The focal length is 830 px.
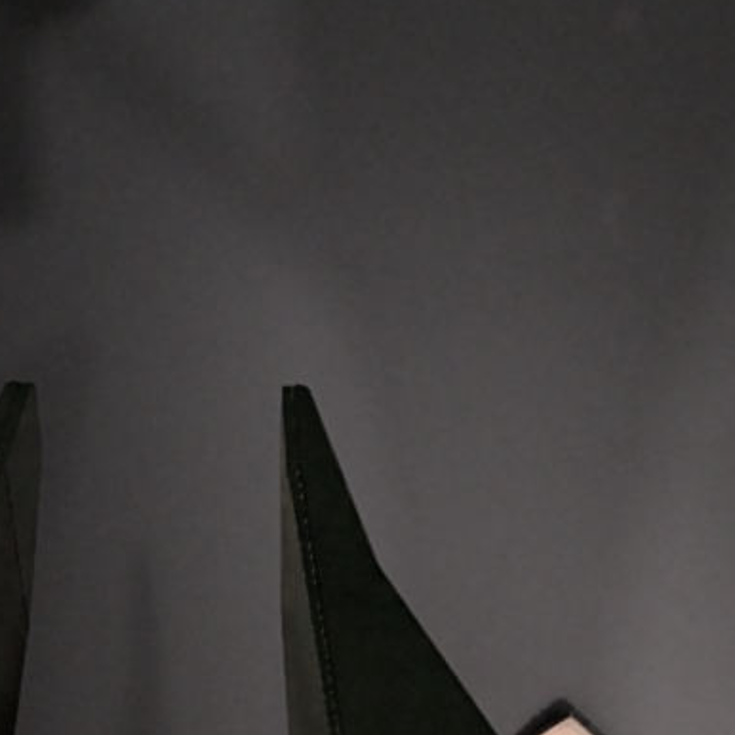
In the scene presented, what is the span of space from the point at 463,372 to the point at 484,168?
1.67 inches

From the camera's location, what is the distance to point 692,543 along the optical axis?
0.210 metres

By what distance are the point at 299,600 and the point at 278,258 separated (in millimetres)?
83

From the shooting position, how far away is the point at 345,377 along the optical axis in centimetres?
16.7

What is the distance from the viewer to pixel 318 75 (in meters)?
0.134

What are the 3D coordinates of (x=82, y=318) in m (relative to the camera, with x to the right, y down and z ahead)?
(-0.053, -0.009, 0.149)

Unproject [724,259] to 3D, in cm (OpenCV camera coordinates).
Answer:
(6.7, -2.2, 17.1)

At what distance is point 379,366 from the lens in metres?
0.168

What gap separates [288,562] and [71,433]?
0.292 feet

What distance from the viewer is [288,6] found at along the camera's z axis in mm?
127

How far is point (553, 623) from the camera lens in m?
0.216

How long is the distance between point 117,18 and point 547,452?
123 millimetres

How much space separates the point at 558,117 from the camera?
0.148m

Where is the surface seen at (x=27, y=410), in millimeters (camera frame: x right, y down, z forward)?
(-38, 5, 90)

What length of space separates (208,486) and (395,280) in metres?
0.058

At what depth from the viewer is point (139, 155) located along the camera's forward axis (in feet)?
0.442

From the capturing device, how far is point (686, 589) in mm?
218
